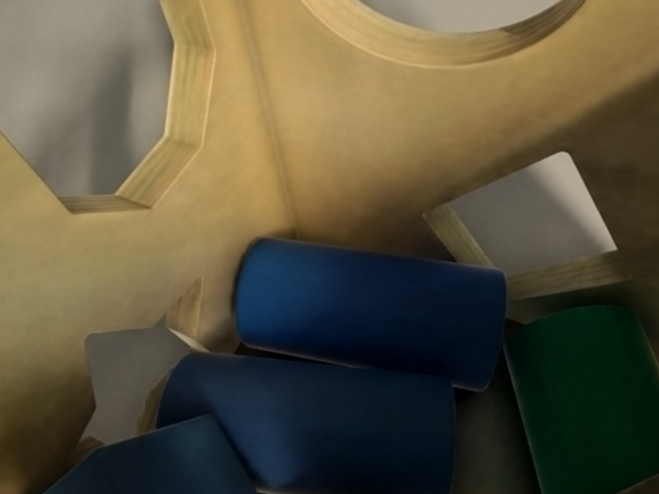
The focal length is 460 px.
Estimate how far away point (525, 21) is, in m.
0.072
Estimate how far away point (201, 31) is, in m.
0.078
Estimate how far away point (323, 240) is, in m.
0.138
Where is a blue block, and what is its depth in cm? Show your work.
Location: (323, 325)
Opposite edges: (237, 288), (503, 332)
Span in pixels = √((503 − 237)² + (332 − 288)²) = 270 px
True span ≈ 5.9 cm
Distance = focal length × true span / span in pixels = 460 × 5.9 / 270 = 10.1 cm
